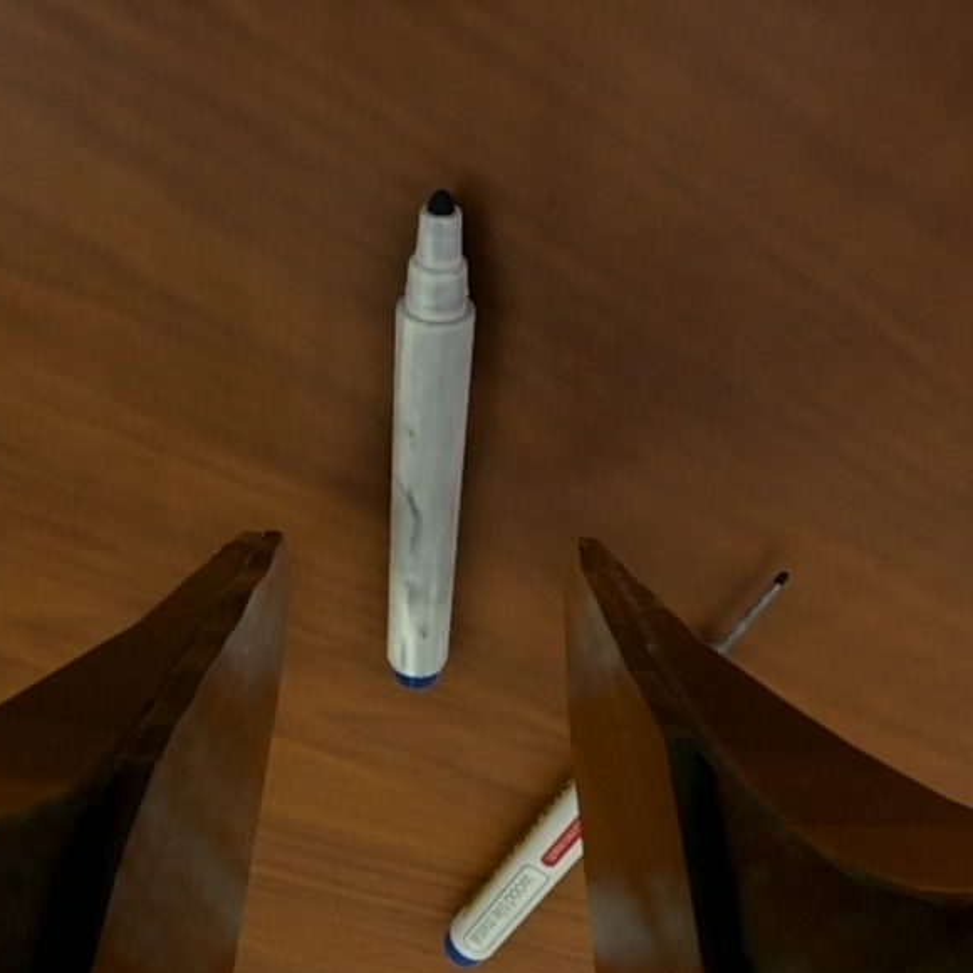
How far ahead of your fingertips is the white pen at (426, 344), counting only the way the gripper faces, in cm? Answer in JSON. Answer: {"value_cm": 1.3}
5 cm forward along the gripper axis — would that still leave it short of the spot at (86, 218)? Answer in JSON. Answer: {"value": false}
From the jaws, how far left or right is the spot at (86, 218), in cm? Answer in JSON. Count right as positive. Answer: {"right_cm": -4.2}
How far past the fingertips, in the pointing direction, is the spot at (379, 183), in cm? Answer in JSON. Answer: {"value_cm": 2.7}
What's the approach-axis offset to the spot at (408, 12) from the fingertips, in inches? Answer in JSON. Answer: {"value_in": 1.2}
